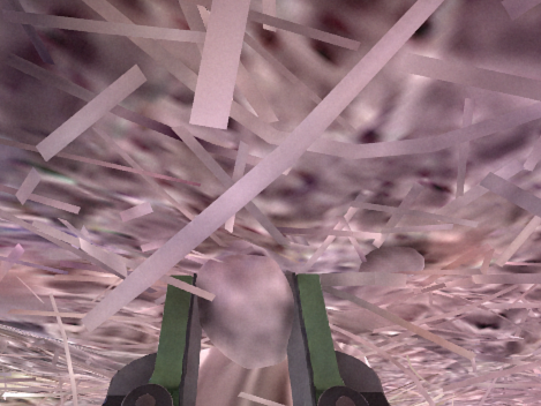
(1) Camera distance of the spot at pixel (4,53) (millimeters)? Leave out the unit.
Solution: 81
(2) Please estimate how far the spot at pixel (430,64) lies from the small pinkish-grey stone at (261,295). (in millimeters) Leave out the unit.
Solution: 74
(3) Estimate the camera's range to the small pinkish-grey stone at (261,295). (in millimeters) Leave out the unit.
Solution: 122
